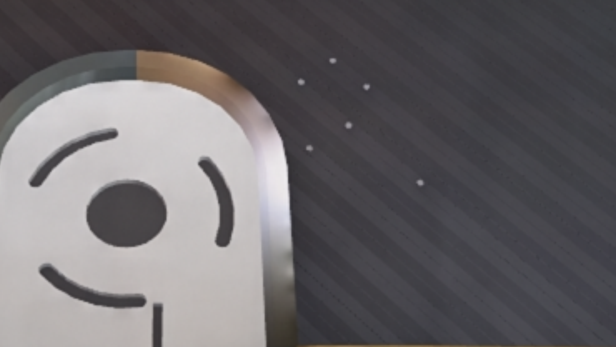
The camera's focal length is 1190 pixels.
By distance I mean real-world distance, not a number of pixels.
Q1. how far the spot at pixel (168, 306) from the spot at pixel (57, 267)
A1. 0.9 cm

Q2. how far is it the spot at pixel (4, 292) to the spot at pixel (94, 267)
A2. 0.7 cm

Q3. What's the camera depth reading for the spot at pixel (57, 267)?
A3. 8.3 cm

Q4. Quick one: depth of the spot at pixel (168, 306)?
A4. 8.2 cm

